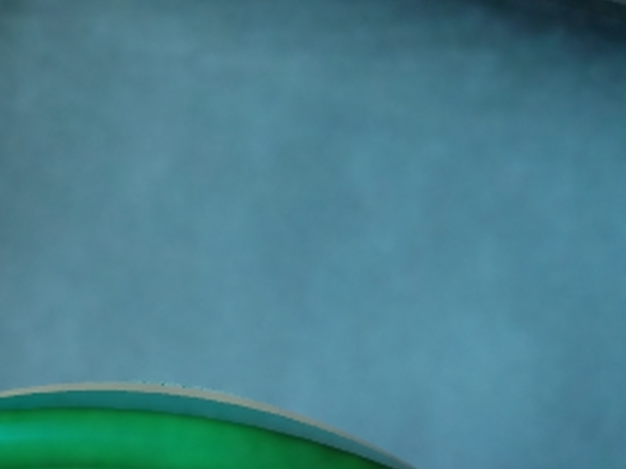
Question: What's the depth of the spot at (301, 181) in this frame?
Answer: about 19.8 cm

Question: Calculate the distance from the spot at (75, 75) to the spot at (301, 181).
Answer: about 3.0 cm

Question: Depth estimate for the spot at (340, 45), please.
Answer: about 19.9 cm

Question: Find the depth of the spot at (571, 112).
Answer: about 20.0 cm

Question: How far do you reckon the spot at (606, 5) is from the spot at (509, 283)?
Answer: about 3.5 cm

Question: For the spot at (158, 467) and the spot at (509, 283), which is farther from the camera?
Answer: the spot at (509, 283)

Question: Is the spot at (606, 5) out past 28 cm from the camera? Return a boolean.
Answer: false

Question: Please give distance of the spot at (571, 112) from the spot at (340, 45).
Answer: about 2.9 cm

